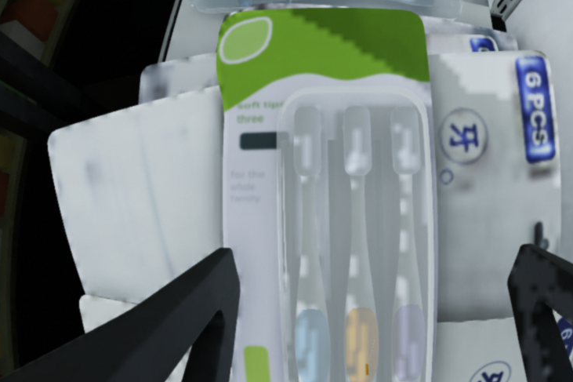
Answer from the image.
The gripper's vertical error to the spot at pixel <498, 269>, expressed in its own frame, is 5 centimeters down.
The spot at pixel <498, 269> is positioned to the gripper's right.
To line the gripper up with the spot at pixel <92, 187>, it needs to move 12 centimeters to the left.
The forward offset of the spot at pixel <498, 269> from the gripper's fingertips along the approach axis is 5 centimeters.
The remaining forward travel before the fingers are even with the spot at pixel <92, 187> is 5 centimeters.
